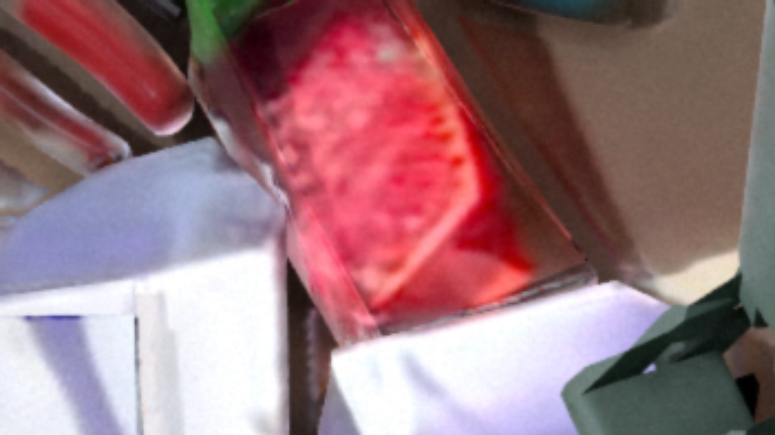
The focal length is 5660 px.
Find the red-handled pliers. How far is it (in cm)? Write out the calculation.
Pixel: (126, 62)
Opposite edges: (86, 70), (132, 15)
Apparent size = sqrt((132 - 86)^2 + (70 - 15)^2) = 72 px
Actual size ≈ 1.7 cm
Distance = focal length * actual size / apparent size = 5660 * 1.7 / 72 = 133.6 cm
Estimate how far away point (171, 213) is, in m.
1.304
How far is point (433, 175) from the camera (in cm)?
131.3
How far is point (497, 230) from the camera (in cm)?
130.7
